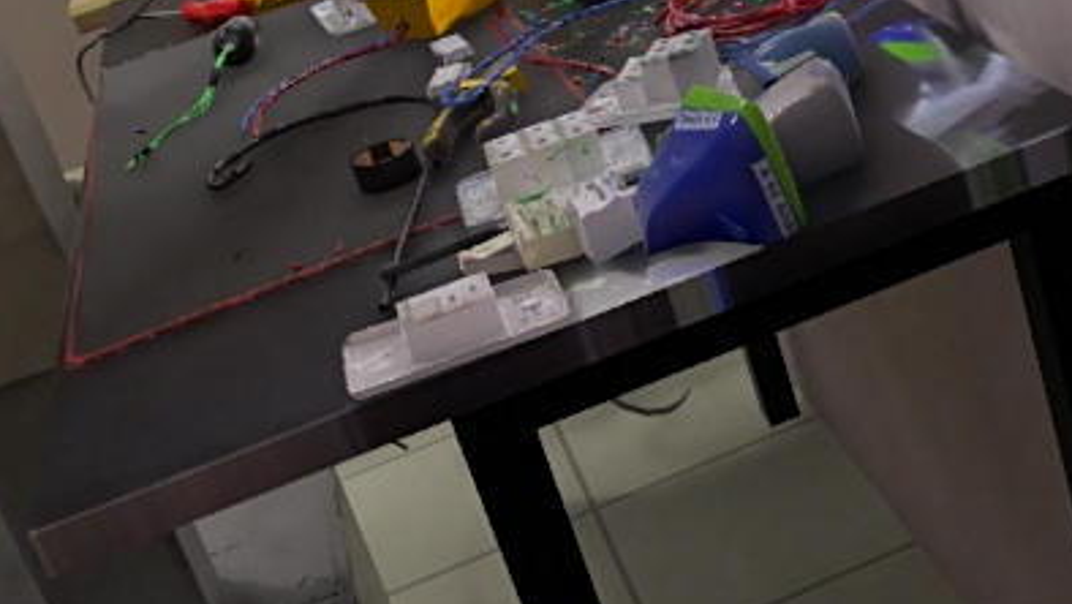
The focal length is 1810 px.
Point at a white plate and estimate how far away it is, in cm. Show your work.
Position in the image: (472, 306)
Edge pixels: (343, 363), (560, 285)
Size in pixels = √((560 - 343)² + (363 - 285)²) = 231 px
Physical size ≈ 11.8 cm
Depth = focal length × physical size / size in pixels = 1810 × 11.8 / 231 = 92.5 cm
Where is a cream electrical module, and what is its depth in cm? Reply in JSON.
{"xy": [534, 240], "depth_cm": 98.3}
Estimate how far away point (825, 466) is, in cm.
209.9
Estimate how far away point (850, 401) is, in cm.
198.6
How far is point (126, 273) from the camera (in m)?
1.154
